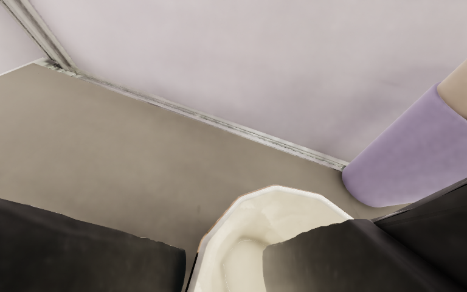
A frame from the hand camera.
gripper to pixel (75, 124) move?? left right up down fwd back
Use centimeters. A rough figure will do.
left: 23, then up: 6, then forward: 17

Is the tool tip left of pixel (455, 171)? Return a boolean.
true

sideways + vertical offset from gripper axis to pixel (258, 59)
Use centimeters. A rough figure will do.
right: 4, then up: 15

how much further does the gripper need to advance to be level with pixel (258, 59)
Use centimeters. A rough figure will do. Leave out the unit.
16

how far ahead of the gripper tips is pixel (455, 171) along its axis
Use centimeters. A rough figure will do. Leave out the unit.
5

In the wrist cam view, is pixel (455, 171) up or down from where the gripper points, and by how much, in centimeters? A rough figure will do.
up: 2

